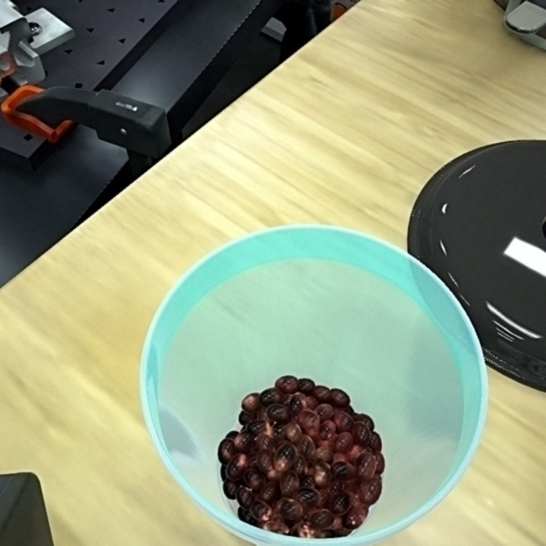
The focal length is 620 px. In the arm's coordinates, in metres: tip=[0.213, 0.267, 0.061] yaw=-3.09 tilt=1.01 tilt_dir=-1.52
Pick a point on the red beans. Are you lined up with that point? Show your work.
Red beans: at (237, 470)
Where the gripper would land if lowered vertically: below the picture
Offset right in the picture ~ -0.022 m
Offset up in the picture ~ 0.023 m
Picture right, in the arm's axes = (cos(yaw), sin(yaw)) = (cos(-3.09), sin(-3.09)) = (-0.999, -0.052)
Picture up, in the arm's axes = (-sin(yaw), cos(yaw)) = (0.052, -0.999)
Move = offset right * picture right + offset up * picture up = -0.022 * (-0.999, -0.052) + 0.023 * (0.052, -0.999) = (0.023, -0.022) m
Goal = tip + move = (0.213, 0.267) + (0.023, -0.022) = (0.236, 0.245) m
Distance to move = sqrt(0.023**2 + (-0.022)**2) = 0.032 m
Lined up (within 0.02 m)? 0.032 >= 0.02, so no
